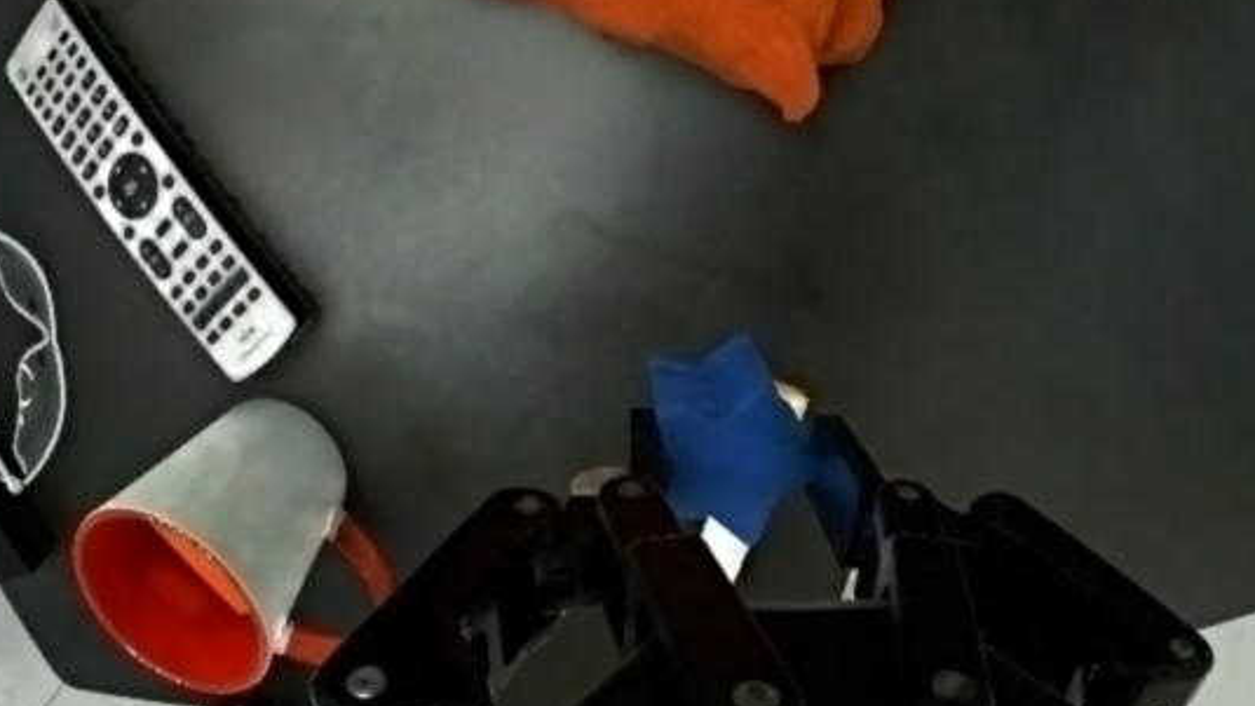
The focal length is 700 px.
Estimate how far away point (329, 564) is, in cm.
34.5
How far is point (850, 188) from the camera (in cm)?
24.7
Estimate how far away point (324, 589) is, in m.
0.354
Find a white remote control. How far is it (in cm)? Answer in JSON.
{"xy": [158, 174], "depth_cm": 23.2}
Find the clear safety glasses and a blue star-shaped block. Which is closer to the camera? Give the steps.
Clear safety glasses: pixel (50, 406), depth ≈ 30.3 cm
Blue star-shaped block: pixel (733, 449), depth ≈ 15.9 cm
Depths: 15.9 < 30.3
Closer: blue star-shaped block
